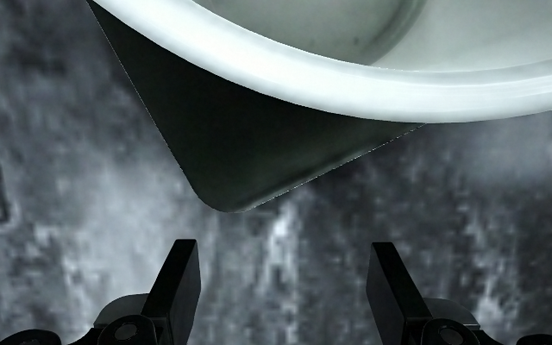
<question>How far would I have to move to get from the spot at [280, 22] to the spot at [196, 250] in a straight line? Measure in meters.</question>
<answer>0.077</answer>
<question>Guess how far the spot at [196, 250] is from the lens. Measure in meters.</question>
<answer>0.121</answer>
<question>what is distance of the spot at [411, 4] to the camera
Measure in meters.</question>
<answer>0.106</answer>
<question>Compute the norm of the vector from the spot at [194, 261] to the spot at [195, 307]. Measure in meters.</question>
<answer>0.015</answer>
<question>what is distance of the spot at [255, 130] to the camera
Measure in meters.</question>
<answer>0.122</answer>
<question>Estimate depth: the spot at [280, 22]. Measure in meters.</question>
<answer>0.108</answer>
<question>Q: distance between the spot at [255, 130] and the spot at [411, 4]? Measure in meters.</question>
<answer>0.061</answer>
